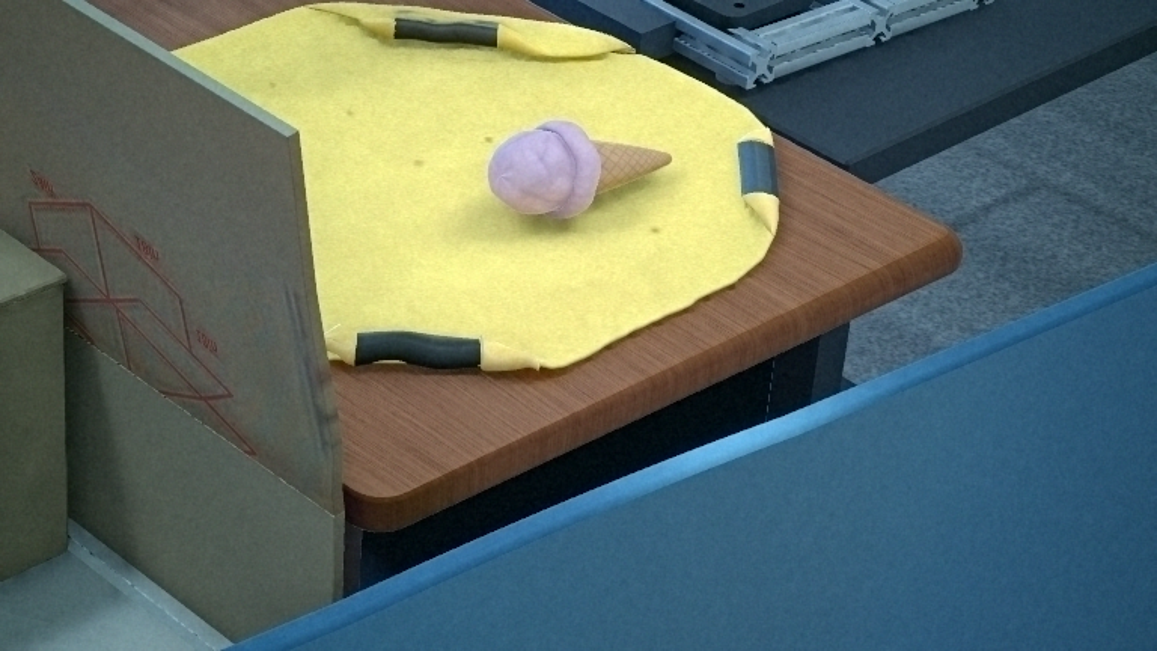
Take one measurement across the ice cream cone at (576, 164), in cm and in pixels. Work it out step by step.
True size: about 3.7 cm
Edge pixels: (552, 120), (593, 195)
Apparent size = sqrt((593 - 552)^2 + (195 - 120)^2) = 85 px
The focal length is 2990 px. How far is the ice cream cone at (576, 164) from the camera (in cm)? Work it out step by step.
Depth = focal length * true size / apparent size = 2990 * 3.7 / 85 = 130.2 cm
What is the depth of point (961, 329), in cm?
255.6
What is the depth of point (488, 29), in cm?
139.6
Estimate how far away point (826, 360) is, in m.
1.562
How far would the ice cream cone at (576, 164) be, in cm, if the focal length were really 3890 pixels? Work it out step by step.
Depth = focal length * true size / apparent size = 3890 * 3.7 / 85 = 169.3 cm
